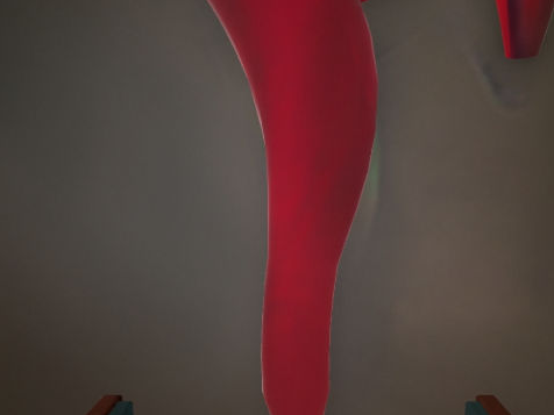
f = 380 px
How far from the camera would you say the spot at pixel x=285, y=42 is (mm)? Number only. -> 186
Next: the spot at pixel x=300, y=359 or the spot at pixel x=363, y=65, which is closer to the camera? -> spot at pixel x=363, y=65
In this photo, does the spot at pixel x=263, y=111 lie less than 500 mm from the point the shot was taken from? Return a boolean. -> True
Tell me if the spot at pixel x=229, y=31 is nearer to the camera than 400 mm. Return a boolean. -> True
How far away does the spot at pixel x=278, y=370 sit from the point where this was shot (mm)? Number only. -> 230
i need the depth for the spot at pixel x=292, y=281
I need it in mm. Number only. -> 222
